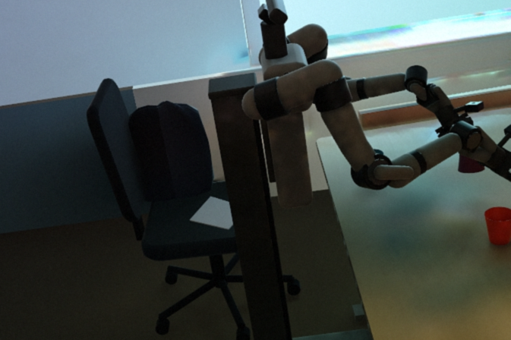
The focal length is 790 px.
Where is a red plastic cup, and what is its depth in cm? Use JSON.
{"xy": [500, 225], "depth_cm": 205.0}
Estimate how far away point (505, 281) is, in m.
1.951
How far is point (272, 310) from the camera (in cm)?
233.2
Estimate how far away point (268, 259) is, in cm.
225.1
